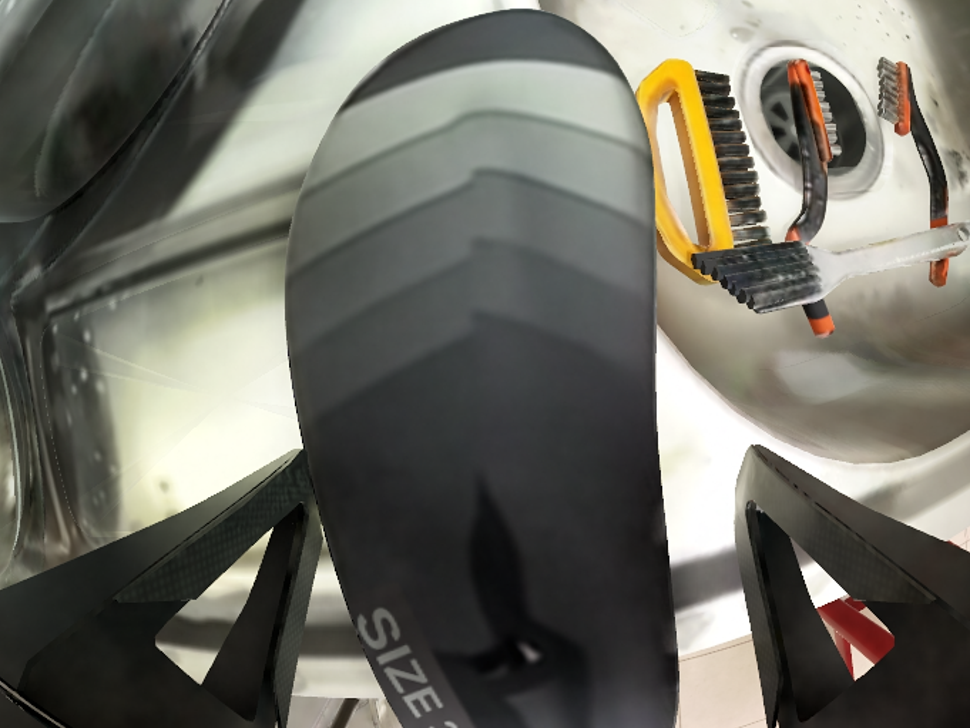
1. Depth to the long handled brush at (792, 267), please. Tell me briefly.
It's roughly 21.3 cm from the lens.
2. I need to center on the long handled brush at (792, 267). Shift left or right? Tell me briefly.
For the long handled brush at (792, 267), it's right.
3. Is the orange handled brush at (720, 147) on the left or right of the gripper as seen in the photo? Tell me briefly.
Right, as far as I can tell.
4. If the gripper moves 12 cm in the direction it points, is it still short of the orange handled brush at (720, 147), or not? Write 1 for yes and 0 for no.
1
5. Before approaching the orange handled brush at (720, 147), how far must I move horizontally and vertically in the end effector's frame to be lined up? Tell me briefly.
Move 9.7 cm right and 5.0 cm up.
